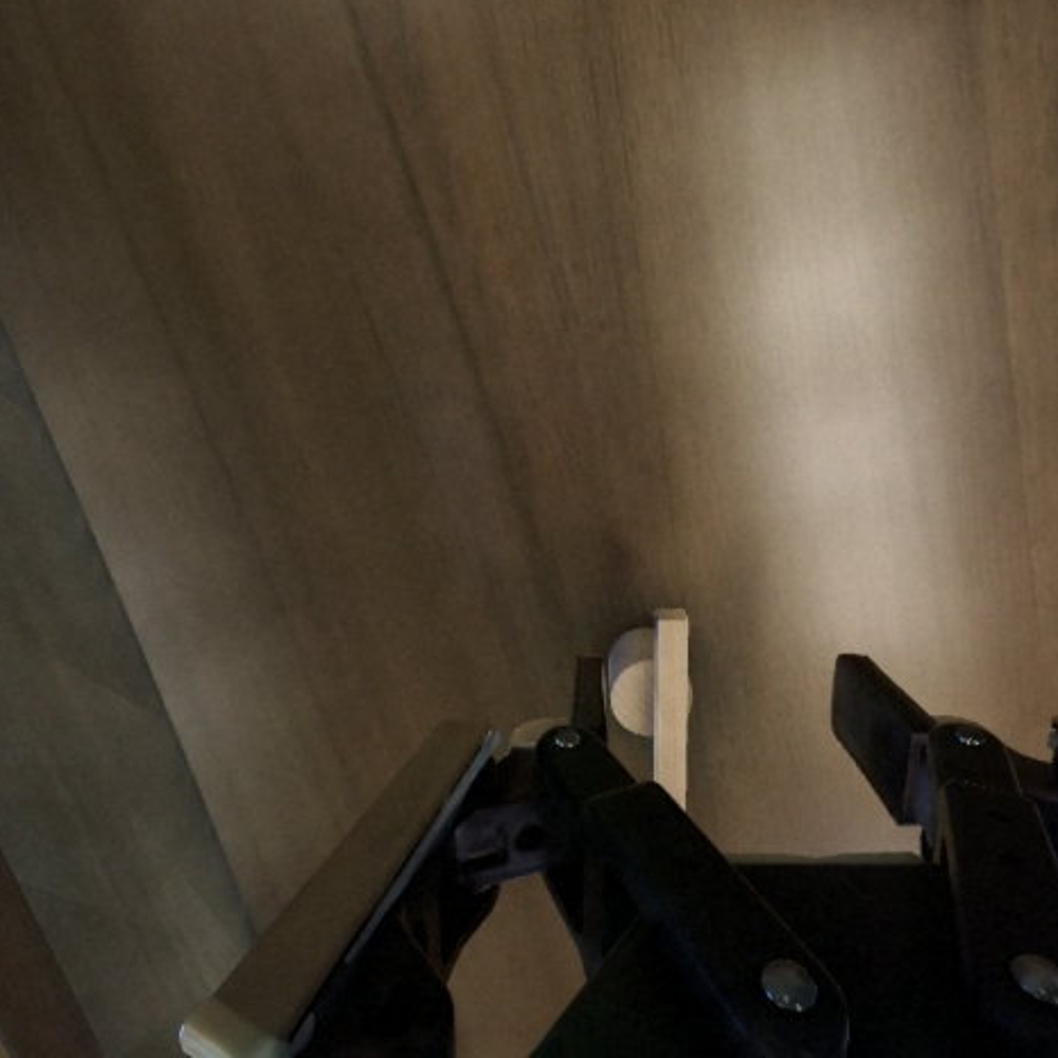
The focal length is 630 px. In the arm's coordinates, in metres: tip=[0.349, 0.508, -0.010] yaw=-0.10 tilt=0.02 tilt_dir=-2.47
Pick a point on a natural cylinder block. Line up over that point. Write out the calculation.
Natural cylinder block: pixel (634, 661)
Going straight down, the gripper lands at: (678, 584)
Error right in the picture: about -0.018 m
Error up in the picture: about -0.018 m
Picture right, in the arm's axes = (cos(yaw), sin(yaw)) = (cos(-0.10), sin(-0.10)) = (0.995, -0.100)
Picture up, in the arm's axes = (-sin(yaw), cos(yaw)) = (0.100, 0.995)
Move = error right * picture right + error up * picture up = -0.018 * (0.995, -0.100) + (-0.018) * (0.100, 0.995) = (-0.020, -0.016) m
Goal = tip + move = (0.349, 0.508) + (-0.020, -0.016) = (0.329, 0.492) m
Length of the move = sqrt((-0.020)^2 + (-0.016)^2) = 0.026 m
Lined up before moving (within 0.02 m)? 0.026 >= 0.02, so no
